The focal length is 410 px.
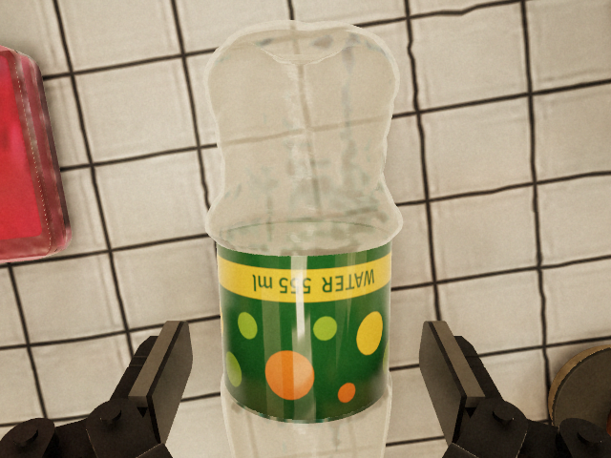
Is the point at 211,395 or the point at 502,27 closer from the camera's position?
the point at 502,27

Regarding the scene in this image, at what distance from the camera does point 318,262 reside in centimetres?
11.6

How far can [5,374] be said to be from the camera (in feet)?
0.626

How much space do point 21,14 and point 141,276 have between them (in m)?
0.119

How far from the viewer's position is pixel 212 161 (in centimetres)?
17.7

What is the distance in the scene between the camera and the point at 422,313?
0.617 feet

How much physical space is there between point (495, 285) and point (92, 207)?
0.184 m

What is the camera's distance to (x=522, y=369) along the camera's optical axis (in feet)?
0.630

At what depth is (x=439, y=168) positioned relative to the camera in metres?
0.178

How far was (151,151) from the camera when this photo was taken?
176 mm

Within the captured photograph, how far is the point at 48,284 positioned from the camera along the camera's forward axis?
18.4 cm

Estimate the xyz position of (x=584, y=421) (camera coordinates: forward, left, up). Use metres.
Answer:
(0.104, -0.071, -0.049)

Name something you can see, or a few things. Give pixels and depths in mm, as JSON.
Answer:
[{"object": "clear plastic bottle", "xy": [328, 93], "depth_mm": 109}]

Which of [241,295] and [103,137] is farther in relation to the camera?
[103,137]

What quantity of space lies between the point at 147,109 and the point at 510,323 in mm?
189

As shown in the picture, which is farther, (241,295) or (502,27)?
(502,27)

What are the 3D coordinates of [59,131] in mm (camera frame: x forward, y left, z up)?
(174, 106, 42)

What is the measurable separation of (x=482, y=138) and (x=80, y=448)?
0.179 meters
